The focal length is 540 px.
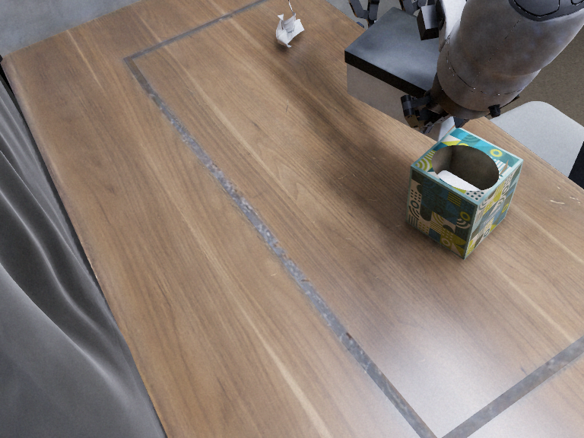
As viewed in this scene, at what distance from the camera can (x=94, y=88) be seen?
1.183 meters

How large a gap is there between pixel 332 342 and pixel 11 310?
498mm

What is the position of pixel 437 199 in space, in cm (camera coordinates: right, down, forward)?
(20.8, -2.8, 76.8)

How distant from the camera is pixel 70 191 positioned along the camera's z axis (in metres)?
0.995

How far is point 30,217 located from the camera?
24.21 inches

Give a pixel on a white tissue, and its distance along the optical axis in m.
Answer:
(286, 36), 1.165 m

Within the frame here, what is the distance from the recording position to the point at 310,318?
782mm

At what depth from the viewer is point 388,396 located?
2.296ft

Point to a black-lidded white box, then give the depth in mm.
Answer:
[366,85], 755 mm

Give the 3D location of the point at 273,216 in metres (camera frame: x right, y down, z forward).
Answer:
(-0.031, -0.004, 0.906)

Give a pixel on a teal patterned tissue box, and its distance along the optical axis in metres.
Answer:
(468,211), 0.733 metres

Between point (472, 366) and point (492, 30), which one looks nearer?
point (492, 30)

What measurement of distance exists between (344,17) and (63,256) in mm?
867

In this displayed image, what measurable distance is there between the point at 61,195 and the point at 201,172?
261mm

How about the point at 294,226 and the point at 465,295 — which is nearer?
the point at 465,295

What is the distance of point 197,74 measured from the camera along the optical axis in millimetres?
1174

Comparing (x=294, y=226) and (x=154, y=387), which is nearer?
(x=154, y=387)

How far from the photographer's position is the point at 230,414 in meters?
0.708

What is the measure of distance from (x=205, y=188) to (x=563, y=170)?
1104mm

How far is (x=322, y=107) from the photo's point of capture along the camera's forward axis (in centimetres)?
106.2
